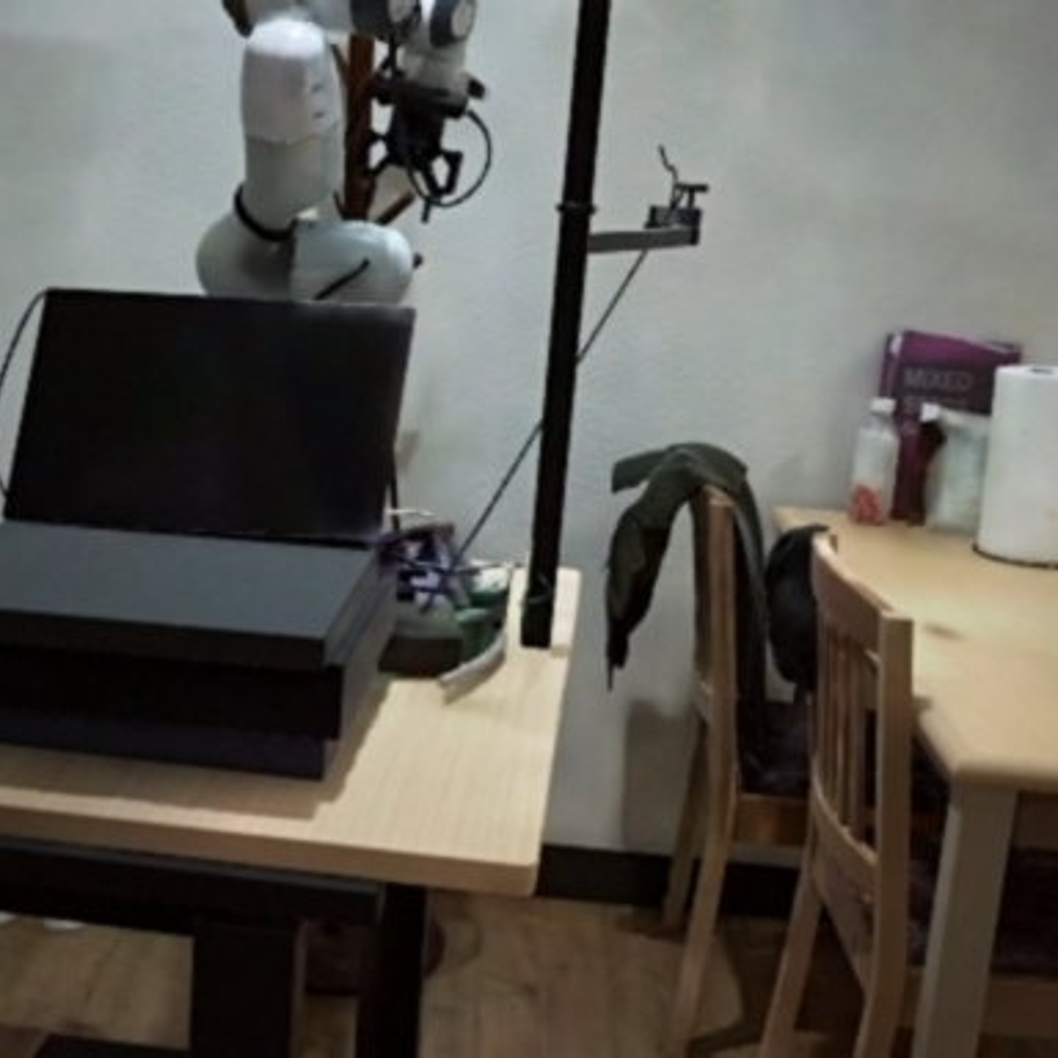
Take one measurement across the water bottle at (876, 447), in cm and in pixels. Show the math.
Actual size ≈ 21.0 cm
Opposite edges: (867, 525), (883, 399)
Size in pixels = √((883 - 867)² + (525 - 399)²) = 127 px
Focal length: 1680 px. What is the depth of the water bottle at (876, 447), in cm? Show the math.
Depth = focal length · actual size / size in pixels = 1680 · 21.0 / 127 = 277.8 cm
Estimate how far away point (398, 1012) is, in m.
2.185
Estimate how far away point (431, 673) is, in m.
1.666
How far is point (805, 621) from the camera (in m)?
2.226
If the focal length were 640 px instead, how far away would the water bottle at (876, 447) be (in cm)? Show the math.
Depth = focal length · actual size / size in pixels = 640 · 21.0 / 127 = 105.8 cm
